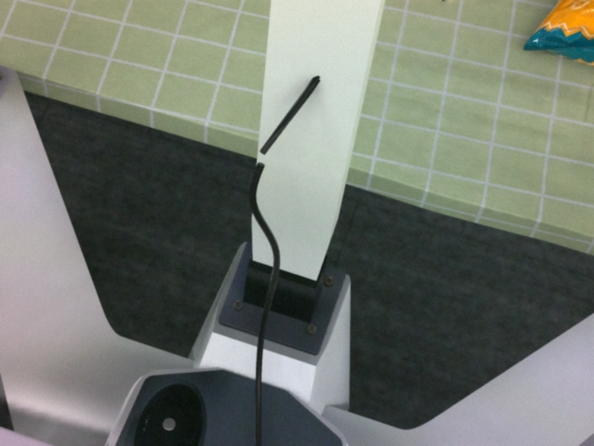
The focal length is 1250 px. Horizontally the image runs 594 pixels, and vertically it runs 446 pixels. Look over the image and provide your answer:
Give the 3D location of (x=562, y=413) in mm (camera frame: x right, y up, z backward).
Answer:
(196, -140, -921)

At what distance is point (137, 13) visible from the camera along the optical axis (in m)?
1.100

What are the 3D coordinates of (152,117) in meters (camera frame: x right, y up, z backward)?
(-0.123, 0.090, -1.064)

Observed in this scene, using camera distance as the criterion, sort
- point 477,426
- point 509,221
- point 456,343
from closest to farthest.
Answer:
point 477,426
point 509,221
point 456,343

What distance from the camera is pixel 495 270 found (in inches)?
72.94

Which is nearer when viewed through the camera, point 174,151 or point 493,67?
point 493,67

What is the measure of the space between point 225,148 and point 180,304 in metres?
0.747

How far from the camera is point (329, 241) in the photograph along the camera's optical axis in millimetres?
807

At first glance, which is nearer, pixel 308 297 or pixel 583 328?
pixel 308 297

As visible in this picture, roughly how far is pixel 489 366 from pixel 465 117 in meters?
0.776

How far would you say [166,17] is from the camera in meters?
1.100

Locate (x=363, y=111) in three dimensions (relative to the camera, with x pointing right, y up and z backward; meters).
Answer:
(0.057, 0.095, -1.070)

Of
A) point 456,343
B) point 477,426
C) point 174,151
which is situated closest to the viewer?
point 477,426

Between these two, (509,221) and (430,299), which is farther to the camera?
(430,299)

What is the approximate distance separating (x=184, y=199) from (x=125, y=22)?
78.9 cm

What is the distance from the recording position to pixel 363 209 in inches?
74.20

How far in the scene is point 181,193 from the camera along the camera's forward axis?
73.83 inches

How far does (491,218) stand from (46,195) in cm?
36.4

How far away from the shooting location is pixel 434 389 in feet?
5.768

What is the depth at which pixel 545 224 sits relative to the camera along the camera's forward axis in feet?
3.389

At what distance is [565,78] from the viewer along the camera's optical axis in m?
1.101

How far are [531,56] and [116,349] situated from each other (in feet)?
1.472

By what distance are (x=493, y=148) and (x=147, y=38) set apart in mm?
313
